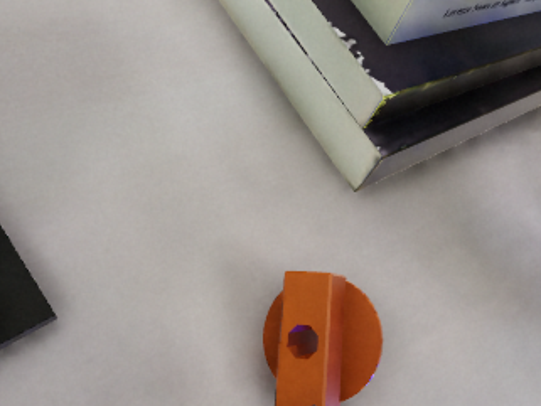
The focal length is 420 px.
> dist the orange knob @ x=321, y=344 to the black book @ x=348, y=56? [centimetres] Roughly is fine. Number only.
11
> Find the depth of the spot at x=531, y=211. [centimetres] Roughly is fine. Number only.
21
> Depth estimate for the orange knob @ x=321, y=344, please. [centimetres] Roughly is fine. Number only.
12
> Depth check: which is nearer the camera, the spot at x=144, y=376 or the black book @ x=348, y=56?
spot at x=144, y=376
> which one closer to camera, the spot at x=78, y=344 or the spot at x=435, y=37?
spot at x=78, y=344
